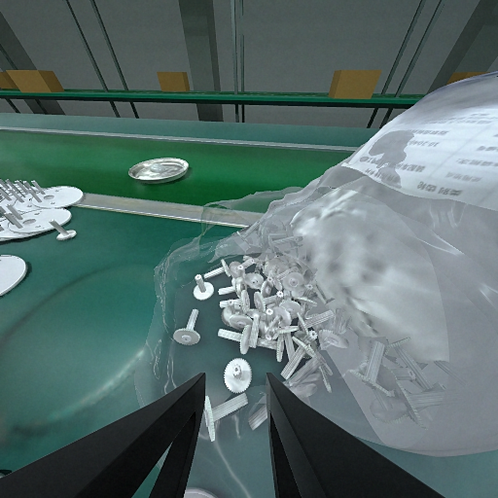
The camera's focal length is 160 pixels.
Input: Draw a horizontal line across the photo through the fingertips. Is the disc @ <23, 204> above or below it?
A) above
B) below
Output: A
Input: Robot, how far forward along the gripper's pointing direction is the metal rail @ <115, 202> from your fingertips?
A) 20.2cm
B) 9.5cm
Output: A
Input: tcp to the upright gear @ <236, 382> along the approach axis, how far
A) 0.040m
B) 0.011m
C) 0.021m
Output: A
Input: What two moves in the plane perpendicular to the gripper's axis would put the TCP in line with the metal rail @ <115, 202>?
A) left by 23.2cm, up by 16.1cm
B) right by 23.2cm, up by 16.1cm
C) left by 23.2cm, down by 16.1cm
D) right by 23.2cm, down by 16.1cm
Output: A
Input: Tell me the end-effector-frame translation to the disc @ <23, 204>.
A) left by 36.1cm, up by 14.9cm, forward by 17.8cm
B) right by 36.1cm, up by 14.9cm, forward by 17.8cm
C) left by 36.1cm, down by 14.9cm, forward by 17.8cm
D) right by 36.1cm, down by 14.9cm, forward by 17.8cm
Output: A
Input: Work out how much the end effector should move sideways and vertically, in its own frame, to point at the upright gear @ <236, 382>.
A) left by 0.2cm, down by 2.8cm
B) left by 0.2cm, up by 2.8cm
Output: A
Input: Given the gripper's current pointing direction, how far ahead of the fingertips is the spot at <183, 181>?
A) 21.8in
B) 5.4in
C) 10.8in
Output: C
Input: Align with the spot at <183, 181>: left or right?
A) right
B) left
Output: B
